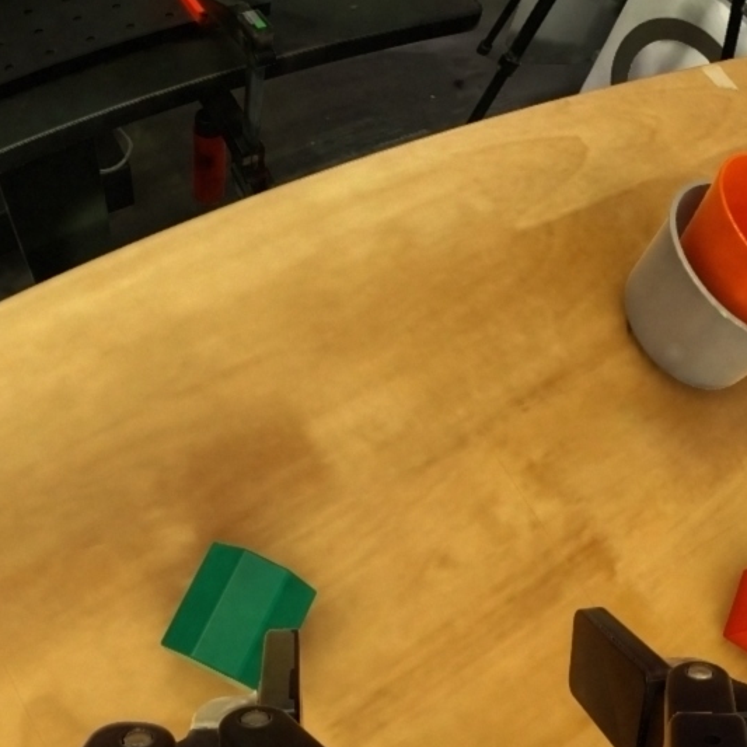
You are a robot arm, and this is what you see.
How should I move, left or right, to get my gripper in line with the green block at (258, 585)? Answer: From what I can see, left.
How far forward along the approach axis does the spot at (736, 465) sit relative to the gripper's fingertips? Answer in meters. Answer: Close to 0.134 m.
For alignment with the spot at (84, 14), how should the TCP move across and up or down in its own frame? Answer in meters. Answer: To line the gripper up with the spot at (84, 14) in its own frame, it should move 0.159 m to the left and 0.271 m up.
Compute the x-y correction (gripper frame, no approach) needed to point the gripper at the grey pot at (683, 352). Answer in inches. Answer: The sideways and vertical offset from the gripper's axis to the grey pot at (683, 352) is 5.4 in to the right and 2.6 in up.
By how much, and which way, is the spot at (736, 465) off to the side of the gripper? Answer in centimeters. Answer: 17.1 cm to the right to line up with the spot at (736, 465).
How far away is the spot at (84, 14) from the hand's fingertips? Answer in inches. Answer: About 16.2 in from the spot at (84, 14).
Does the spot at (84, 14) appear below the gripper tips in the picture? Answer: No.
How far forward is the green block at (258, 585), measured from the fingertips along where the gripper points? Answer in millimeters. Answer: That'd be 56 mm.
